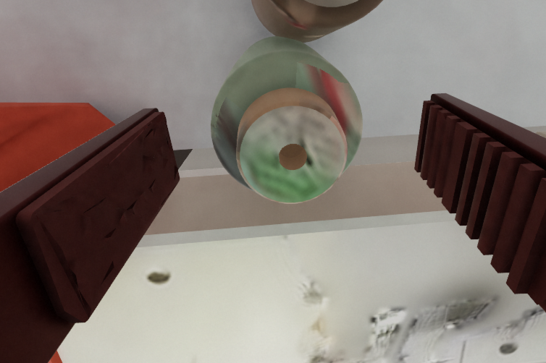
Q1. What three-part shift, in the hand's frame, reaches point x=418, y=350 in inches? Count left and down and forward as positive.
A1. (-2.2, +4.1, +0.3)

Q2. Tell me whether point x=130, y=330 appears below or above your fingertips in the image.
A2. below

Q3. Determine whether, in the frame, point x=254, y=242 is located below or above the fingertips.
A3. below

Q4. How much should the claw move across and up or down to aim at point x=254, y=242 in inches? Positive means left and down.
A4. (+0.6, +1.7)

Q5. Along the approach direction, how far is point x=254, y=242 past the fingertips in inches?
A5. 0.3

